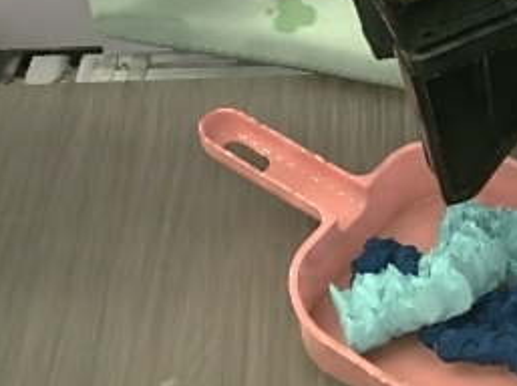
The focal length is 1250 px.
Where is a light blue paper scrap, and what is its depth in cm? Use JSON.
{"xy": [373, 322], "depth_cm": 50.3}
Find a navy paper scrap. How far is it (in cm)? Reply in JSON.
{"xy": [489, 340], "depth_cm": 49.8}
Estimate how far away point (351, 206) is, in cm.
55.8
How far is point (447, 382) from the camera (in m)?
0.505
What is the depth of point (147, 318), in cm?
54.9
